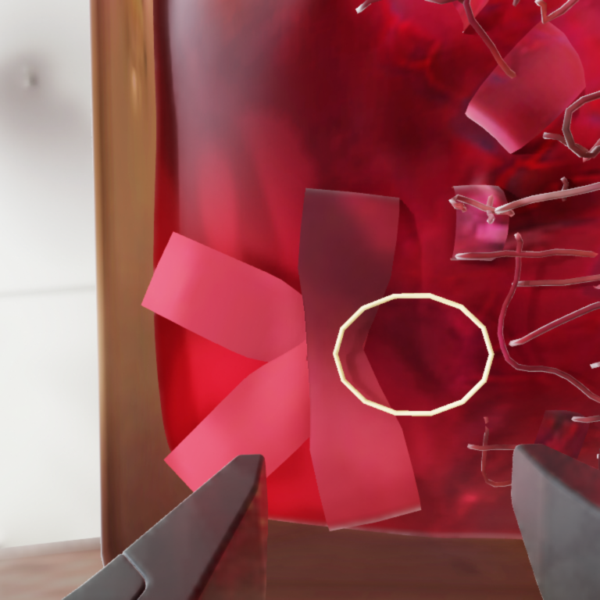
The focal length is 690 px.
(1) What's the z-distance of the red bow at (304, 364) from the camera? [centimeters] A rough figure will do. Answer in a sentence.
Solution: The red bow at (304, 364) sits 14 cm from the camera.
(2) quick q: the spot at pixel (486, 571) farther from cam than the spot at pixel (185, 526)?
Solution: Yes.
(3) Determine whether the spot at pixel (258, 313) or the spot at pixel (587, 23) is closer to the camera. Answer in a sentence.
Solution: Looking at the spot at pixel (258, 313) and the spot at pixel (587, 23), the camera sits closer to the spot at pixel (587, 23).
(4) Find the distance between the spot at pixel (120, 422) and the camera. [centimeters] A rough figure will do. Answer in a sentence.
Solution: In this image, the depth of the spot at pixel (120, 422) is roughly 17 cm.
